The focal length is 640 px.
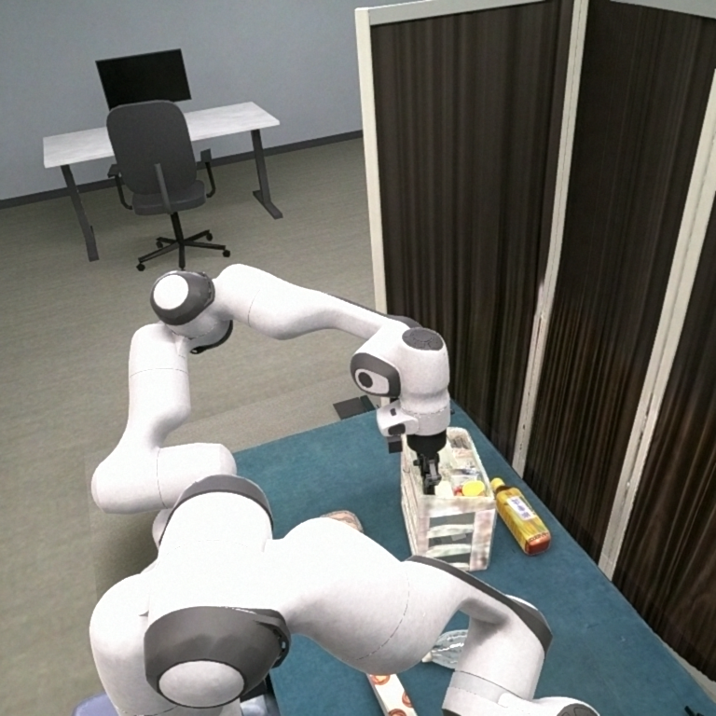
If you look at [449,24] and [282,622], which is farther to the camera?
[449,24]

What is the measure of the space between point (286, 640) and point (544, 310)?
1.520 meters

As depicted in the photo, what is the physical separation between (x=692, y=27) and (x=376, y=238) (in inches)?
29.75

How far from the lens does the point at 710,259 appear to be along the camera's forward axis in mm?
1196

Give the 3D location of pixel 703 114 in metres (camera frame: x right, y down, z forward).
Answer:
(0.608, -0.429, 1.126)

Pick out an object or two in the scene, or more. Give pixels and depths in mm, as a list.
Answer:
- yellow drink bottle [534,535]: 1350 mm

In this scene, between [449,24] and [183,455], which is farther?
[449,24]

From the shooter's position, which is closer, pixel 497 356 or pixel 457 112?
pixel 457 112

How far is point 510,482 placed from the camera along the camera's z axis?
5.102 feet

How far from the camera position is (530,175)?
164.5cm

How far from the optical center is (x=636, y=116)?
1310mm

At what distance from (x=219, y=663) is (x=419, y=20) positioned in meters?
1.287

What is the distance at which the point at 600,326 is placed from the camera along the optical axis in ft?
5.225

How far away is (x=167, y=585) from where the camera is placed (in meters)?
0.545

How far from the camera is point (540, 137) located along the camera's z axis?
159.7 cm

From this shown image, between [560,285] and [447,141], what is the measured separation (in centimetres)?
54.1

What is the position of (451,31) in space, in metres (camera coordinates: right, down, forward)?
(0.201, -0.702, 1.376)

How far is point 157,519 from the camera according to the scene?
4.034 ft
